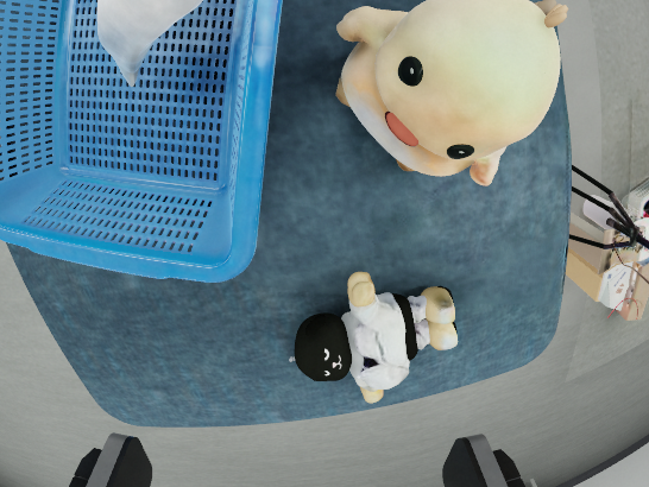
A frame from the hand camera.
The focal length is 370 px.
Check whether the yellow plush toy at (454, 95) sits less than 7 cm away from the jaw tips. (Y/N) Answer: N
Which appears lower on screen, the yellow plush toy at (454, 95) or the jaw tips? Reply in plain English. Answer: The jaw tips are lower in the picture.
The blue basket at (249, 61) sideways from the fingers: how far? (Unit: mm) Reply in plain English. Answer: Lining my fingers up with the blue basket at (249, 61) takes a sideways move of 31 mm to the left.
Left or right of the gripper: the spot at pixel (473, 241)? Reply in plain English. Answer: Relative to the end effector, the spot at pixel (473, 241) falls on the right.
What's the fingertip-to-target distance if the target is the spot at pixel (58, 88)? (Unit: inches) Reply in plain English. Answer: The Euclidean distance from the gripper fingertips to the spot at pixel (58, 88) is 15.2 in.
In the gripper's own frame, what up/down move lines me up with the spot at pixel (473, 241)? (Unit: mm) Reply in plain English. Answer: In the tool frame, the vertical correction needed to align with the spot at pixel (473, 241) is 70 mm down.
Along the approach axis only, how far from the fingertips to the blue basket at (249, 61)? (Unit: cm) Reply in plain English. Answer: The approach-axis offset between the TCP and the blue basket at (249, 61) is 17.7 cm.
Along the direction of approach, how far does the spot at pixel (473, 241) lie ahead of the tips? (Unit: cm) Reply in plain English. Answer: Moving straight along its axis, the tool tip reaches the level of the spot at pixel (473, 241) after 28.4 cm.
